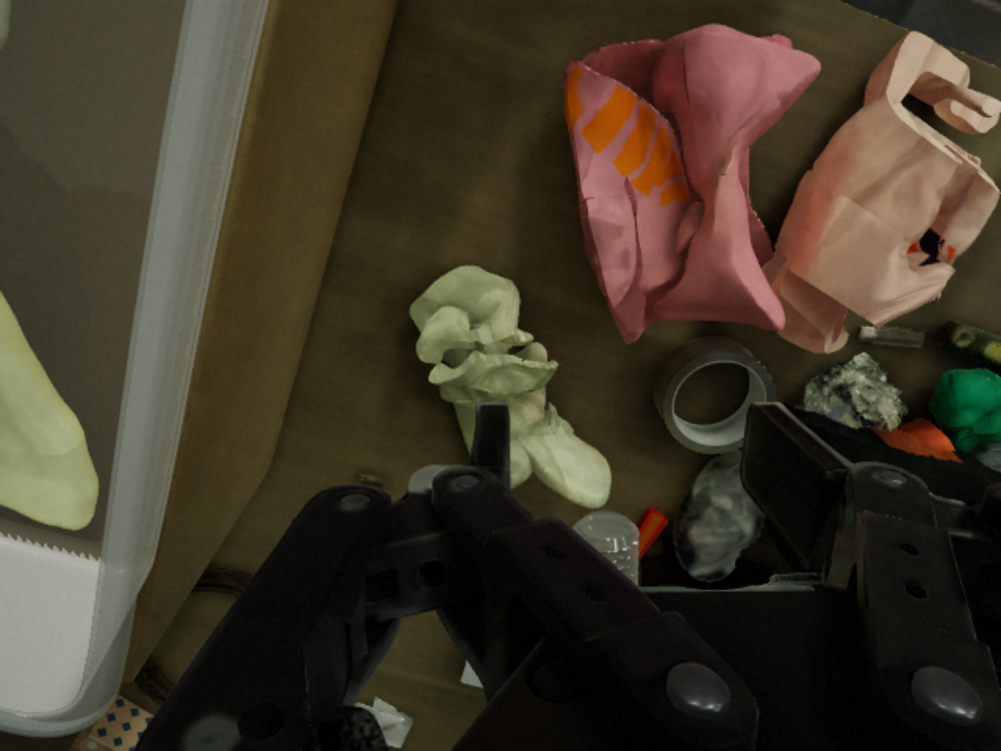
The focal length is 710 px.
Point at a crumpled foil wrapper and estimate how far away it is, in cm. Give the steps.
Position in the image: (878, 415)
Opposite edges: (816, 376), (902, 402)
Span in pixels = sqrt((902 - 816)^2 + (402 - 376)^2) = 90 px
Real span ≈ 8.2 cm
Distance from the camera = focal length * real span / span in pixels = 710 * 8.2 / 90 = 64.7 cm
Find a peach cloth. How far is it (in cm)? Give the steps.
Position in the image: (861, 237)
Opposite edges: (799, 346), (969, 89)
Span in pixels = sqrt((969 - 799)^2 + (346 - 89)^2) = 308 px
Real span ≈ 21.9 cm
Distance from the camera = focal length * real span / span in pixels = 710 * 21.9 / 308 = 50.5 cm
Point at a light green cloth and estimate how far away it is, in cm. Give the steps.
Position in the image: (465, 319)
Opposite edges: (442, 276), (558, 494)
Span in pixels = sqrt((558 - 442)^2 + (494 - 276)^2) = 247 px
Real span ≈ 19.8 cm
Distance from the camera = focal length * real span / span in pixels = 710 * 19.8 / 247 = 56.9 cm
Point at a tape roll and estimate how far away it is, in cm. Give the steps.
Position in the image: (699, 351)
Opposite edges: (676, 441), (744, 346)
Span in pixels = sqrt((744 - 676)^2 + (441 - 346)^2) = 117 px
Real span ≈ 9.8 cm
Distance from the camera = focal length * real span / span in pixels = 710 * 9.8 / 117 = 59.5 cm
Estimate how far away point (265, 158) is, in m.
0.337
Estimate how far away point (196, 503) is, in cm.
42.8
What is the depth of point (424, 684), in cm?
75.8
